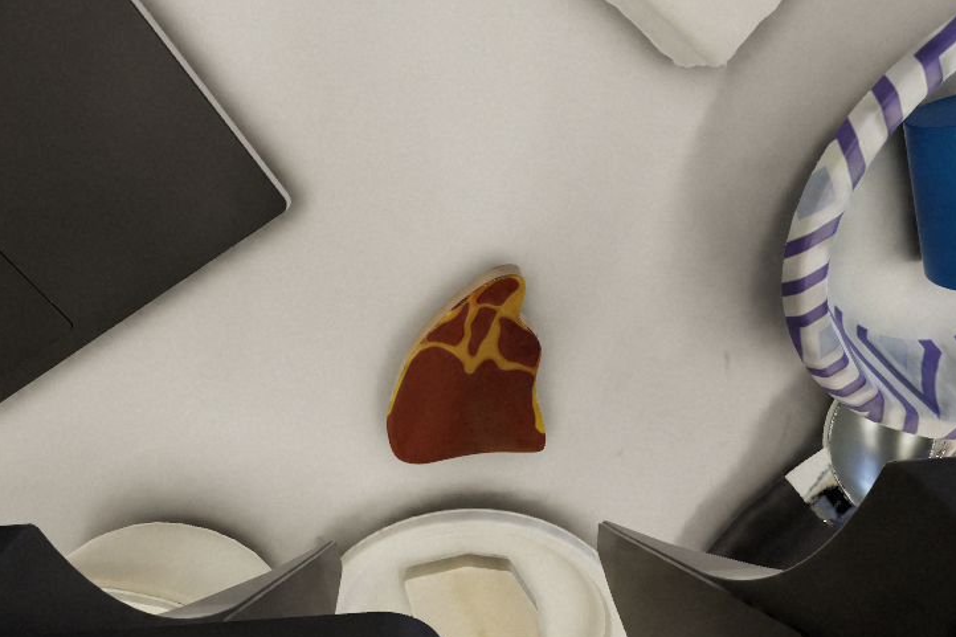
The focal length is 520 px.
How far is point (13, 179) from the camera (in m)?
0.173
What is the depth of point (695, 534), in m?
0.244
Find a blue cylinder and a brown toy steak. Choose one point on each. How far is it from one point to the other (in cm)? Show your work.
Blue cylinder: at (954, 176), depth ≈ 15.8 cm
Brown toy steak: at (473, 390), depth ≈ 20.3 cm
Offset in the image plane ≈ 16.3 cm
Depth offset = 20.3 − 15.8 = 4.5 cm
Straight-line distance = √(offset in the image plane² + depth offset²) = √(16.3² + 4.5²) = 16.9 cm
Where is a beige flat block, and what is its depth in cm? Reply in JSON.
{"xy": [491, 612], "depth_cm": 24.8}
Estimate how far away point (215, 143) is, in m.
0.169
